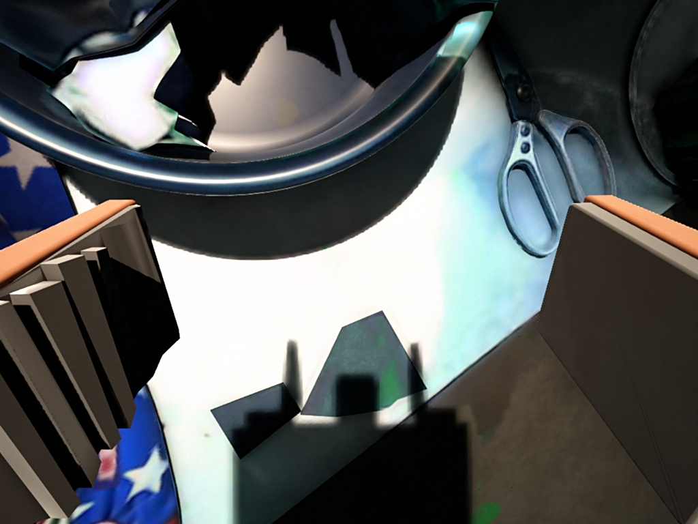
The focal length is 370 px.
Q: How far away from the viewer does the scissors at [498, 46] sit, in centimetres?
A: Roughly 24.5 centimetres.
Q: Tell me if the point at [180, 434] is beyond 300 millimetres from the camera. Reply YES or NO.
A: NO
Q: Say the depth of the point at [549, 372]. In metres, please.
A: Its depth is about 0.302 metres.
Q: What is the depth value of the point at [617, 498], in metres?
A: About 0.342 metres.
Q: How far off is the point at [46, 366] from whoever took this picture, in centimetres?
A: Approximately 3.8 centimetres.
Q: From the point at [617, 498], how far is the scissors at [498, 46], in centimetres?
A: Estimated: 40.8 centimetres.
